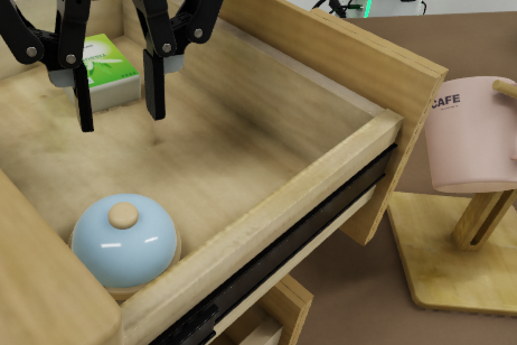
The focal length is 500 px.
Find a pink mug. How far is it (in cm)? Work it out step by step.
Location: (460, 147)
Edges: (485, 76), (494, 191)
Apparent span = sqrt((494 - 485)**2 + (191 - 76)**2) = 115 px
Actual span ~ 10.8 cm
Depth = focal length * actual span / apparent span = 500 * 10.8 / 115 = 47.0 cm
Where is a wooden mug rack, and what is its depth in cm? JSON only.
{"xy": [494, 261], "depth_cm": 55.1}
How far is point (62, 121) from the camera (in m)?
0.380
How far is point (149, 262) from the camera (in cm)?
26.6
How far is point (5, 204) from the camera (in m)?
0.159
